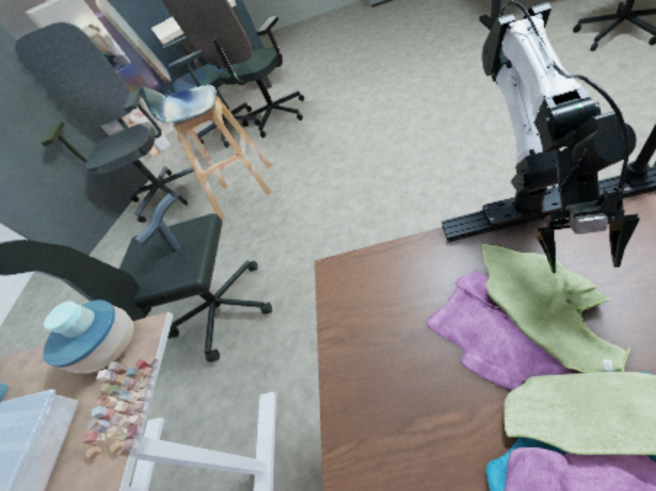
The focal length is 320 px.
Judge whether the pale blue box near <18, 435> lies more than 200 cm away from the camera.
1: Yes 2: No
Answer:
2: No
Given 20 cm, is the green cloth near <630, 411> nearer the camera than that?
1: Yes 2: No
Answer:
2: No
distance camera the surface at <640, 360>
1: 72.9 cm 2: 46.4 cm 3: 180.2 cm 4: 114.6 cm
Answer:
2: 46.4 cm
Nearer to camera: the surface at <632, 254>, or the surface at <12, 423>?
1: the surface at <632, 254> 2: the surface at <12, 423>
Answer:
1: the surface at <632, 254>
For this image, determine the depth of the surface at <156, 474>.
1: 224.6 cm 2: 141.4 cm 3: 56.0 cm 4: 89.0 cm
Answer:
2: 141.4 cm
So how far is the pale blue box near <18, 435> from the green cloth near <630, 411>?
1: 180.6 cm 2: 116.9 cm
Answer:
2: 116.9 cm
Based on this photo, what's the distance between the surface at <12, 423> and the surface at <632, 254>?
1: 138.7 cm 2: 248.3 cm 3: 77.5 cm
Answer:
1: 138.7 cm
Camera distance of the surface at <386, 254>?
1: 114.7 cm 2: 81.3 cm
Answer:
2: 81.3 cm
